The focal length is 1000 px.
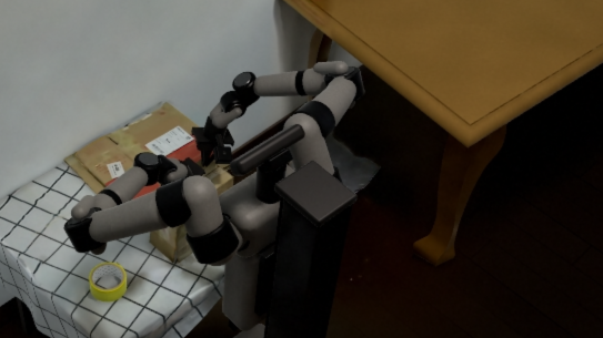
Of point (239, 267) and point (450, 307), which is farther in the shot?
point (450, 307)

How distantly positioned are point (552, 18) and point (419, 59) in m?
0.511

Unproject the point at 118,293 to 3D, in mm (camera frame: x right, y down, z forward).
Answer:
(-469, 318, 2542)

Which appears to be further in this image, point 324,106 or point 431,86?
point 431,86

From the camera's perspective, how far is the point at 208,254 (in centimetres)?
201.2

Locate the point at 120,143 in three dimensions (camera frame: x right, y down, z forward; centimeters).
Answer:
(-52.8, -7.4, 289.5)

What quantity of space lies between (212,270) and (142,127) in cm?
54.6

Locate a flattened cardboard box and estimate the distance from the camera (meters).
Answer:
[90,176], 2.821 meters

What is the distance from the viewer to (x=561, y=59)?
3044 millimetres

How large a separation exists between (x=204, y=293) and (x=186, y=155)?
45.4cm

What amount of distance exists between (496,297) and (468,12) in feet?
3.133

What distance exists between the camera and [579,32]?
3141 mm

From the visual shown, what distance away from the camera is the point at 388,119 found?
388.0cm

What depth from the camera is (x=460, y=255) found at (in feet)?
11.334

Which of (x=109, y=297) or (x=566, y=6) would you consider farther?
(x=566, y=6)

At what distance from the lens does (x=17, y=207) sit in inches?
107.51

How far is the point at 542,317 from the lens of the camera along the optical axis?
130.30 inches

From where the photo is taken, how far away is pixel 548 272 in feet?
11.289
